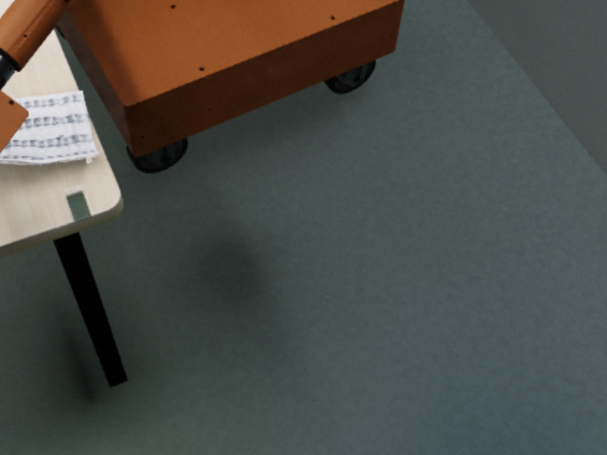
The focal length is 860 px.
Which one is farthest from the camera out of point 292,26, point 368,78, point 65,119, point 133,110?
point 368,78

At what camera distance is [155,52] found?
5.288 feet

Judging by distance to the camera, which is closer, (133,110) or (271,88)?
(133,110)

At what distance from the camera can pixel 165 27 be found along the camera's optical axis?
1.647m

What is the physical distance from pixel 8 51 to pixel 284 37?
828mm

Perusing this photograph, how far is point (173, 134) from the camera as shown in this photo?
5.482 ft

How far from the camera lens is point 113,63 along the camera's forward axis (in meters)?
1.592

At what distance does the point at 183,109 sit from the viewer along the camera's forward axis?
162.8 cm

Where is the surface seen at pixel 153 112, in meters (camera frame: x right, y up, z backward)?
(-0.280, 0.216, -1.587)

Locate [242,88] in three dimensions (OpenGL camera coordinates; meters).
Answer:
(-0.119, 0.273, -1.673)

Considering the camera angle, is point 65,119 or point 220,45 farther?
point 220,45

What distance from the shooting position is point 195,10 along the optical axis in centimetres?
167.6

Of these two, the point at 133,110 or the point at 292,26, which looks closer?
the point at 133,110

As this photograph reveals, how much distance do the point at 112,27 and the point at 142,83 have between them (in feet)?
0.519

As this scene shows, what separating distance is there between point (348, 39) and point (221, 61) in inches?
11.07

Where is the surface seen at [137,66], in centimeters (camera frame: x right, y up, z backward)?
(-31.2, 30.3, -159.1)

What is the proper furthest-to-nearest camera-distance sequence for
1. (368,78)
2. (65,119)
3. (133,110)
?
(368,78) > (133,110) > (65,119)

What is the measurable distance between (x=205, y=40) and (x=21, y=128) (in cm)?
63.3

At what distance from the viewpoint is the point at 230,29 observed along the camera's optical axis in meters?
1.653

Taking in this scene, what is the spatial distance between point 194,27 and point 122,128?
0.241m

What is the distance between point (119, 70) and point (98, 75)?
0.262 ft

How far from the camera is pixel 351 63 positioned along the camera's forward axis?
5.911ft

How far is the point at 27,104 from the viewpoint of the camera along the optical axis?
1.095 meters
